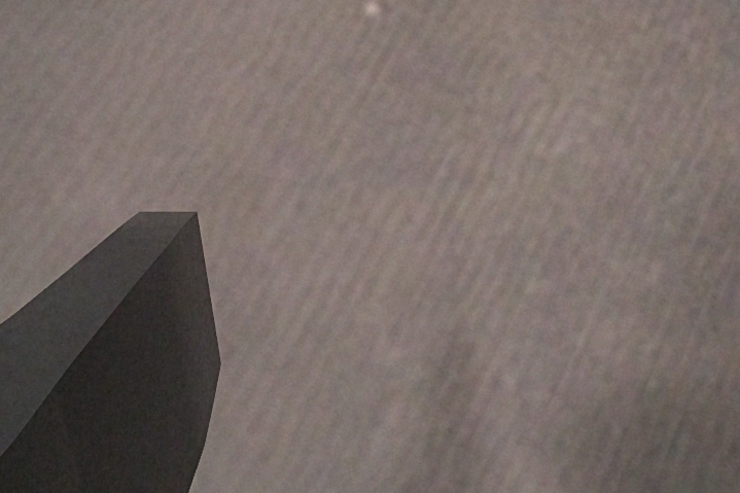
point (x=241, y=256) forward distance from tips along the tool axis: 0.117 m
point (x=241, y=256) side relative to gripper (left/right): left
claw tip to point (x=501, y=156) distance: 0.159 m
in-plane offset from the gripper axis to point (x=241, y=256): 0.071 m to the left, 0.076 m down
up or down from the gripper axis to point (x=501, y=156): down
